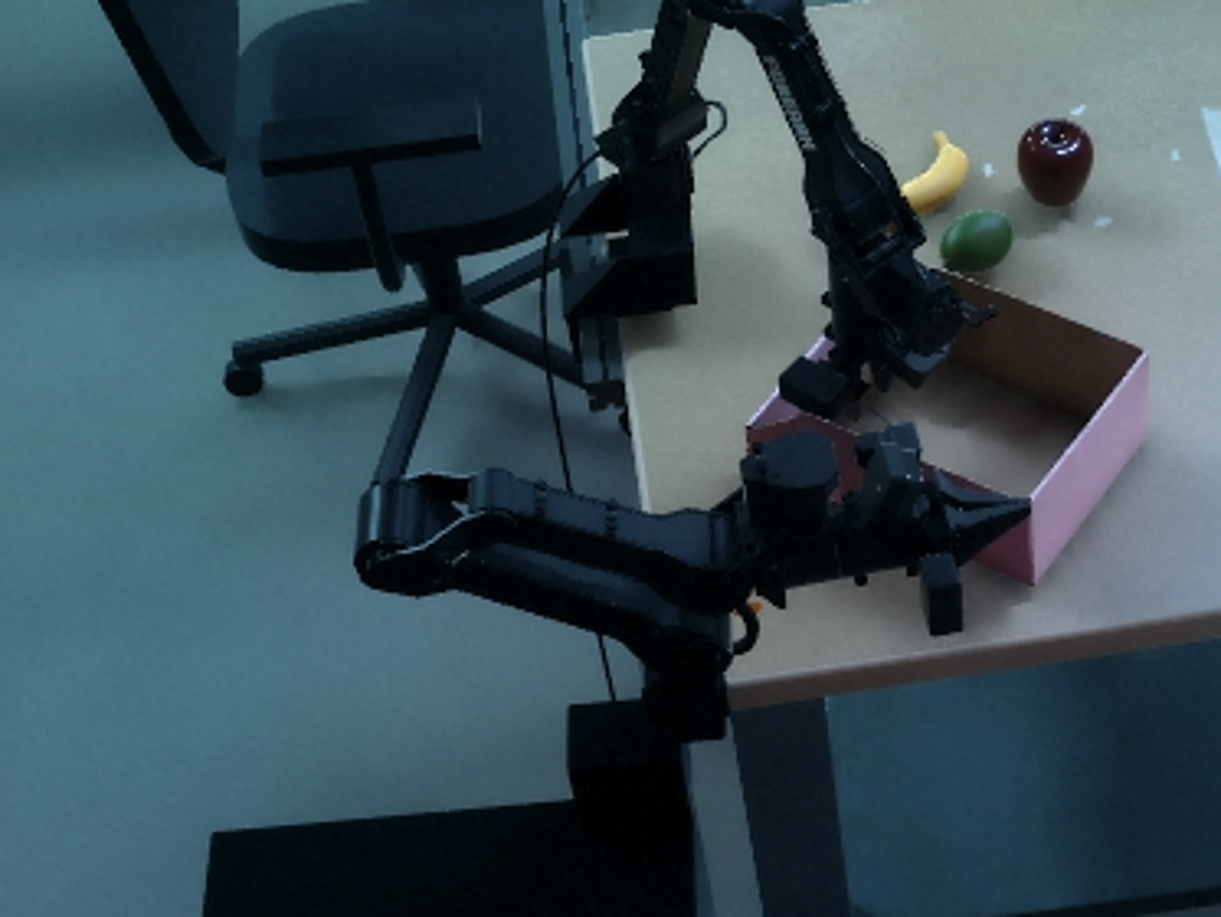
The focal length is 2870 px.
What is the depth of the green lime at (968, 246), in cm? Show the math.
Real span ≈ 7.5 cm
Edge pixels: (943, 259), (1011, 225)
Span in the image = √((1011 - 943)² + (259 - 225)²) = 76 px
Depth = focal length × real span / span in the image = 2870 × 7.5 / 76 = 283.2 cm
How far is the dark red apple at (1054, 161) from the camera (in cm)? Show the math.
Real span ≈ 8.9 cm
Edge pixels: (1054, 118), (1054, 209)
Span in the image = 209 - 118 = 91 px
Depth = focal length × real span / span in the image = 2870 × 8.9 / 91 = 280.7 cm
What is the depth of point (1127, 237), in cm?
282.0
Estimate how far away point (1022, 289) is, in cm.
278.2
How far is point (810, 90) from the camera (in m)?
2.42
